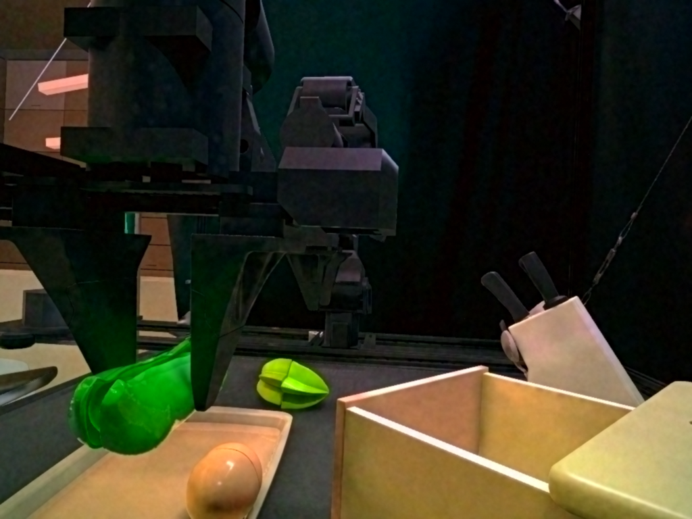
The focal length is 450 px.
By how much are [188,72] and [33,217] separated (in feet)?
0.259

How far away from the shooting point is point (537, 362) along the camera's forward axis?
1.395ft

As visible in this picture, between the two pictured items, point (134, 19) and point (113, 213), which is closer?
point (134, 19)

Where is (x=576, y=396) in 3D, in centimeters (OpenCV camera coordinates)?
(11.6, 6.9, 22.6)

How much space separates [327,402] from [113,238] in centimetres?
37.8

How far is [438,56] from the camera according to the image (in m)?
0.896

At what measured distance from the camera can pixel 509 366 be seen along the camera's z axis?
0.708m

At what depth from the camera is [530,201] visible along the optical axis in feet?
2.875

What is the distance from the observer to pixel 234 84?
0.176 metres

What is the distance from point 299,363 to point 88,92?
1.900ft

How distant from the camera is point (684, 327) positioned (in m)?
0.570

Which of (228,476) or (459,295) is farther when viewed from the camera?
(459,295)

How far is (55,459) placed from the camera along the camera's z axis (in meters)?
0.347

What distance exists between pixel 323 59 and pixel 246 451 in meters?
0.833

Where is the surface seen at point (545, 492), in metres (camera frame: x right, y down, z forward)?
(0.057, 0.066, 0.128)

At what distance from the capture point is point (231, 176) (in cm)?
17.5
